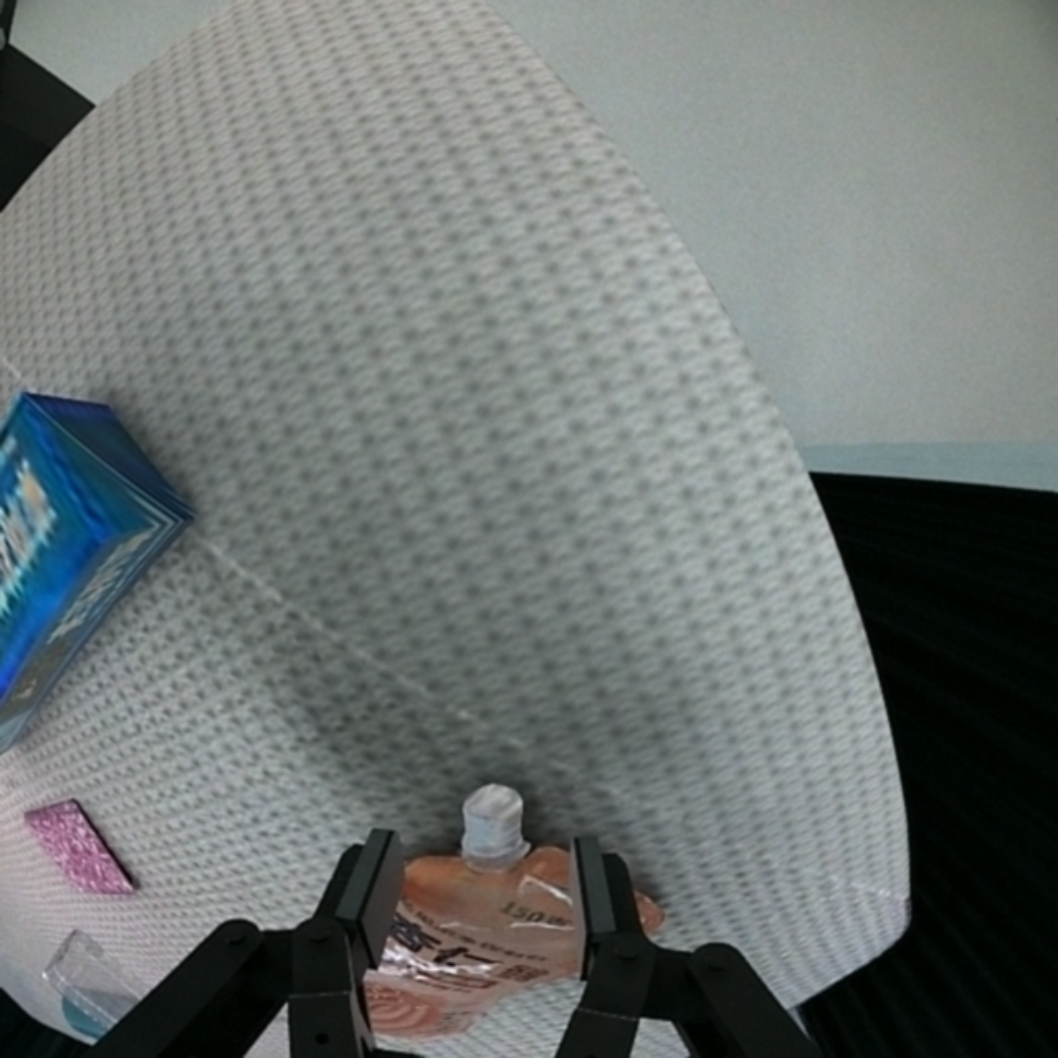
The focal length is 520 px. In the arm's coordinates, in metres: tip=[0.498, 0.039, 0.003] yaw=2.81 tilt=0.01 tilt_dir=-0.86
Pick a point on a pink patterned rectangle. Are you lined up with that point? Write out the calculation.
Pink patterned rectangle: at (78, 853)
Where the gripper would land: (488, 826)
Error right in the picture ~ -0.244 m
Error up in the picture ~ -0.098 m
Picture right, in the arm's axes = (cos(yaw), sin(yaw)) = (cos(2.81), sin(2.81)) = (-0.946, 0.326)
Picture up, in the arm's axes = (-sin(yaw), cos(yaw)) = (-0.326, -0.946)
Move = error right * picture right + error up * picture up = -0.244 * (-0.946, 0.326) + (-0.098) * (-0.326, -0.946) = (0.263, 0.013) m
Goal = tip + move = (0.498, 0.039) + (0.263, 0.013) = (0.761, 0.052) m
Length of the move = sqrt(0.263**2 + 0.013**2) = 0.263 m
Lined up (within 0.02 m)? 0.263 >= 0.02, so no
